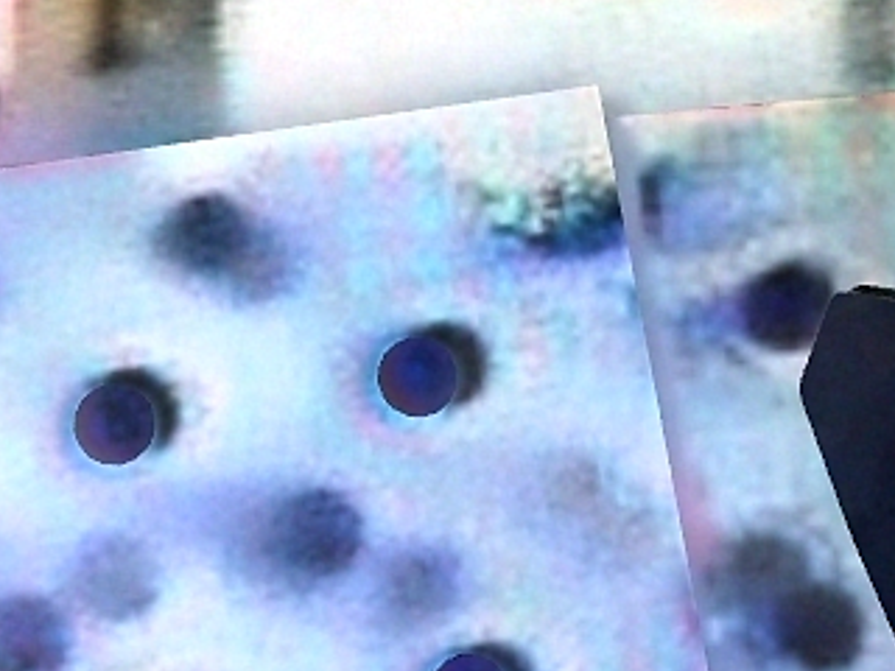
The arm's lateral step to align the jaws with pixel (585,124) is 5.3 cm to the right.
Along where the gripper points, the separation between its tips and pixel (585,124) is 12.1 cm.
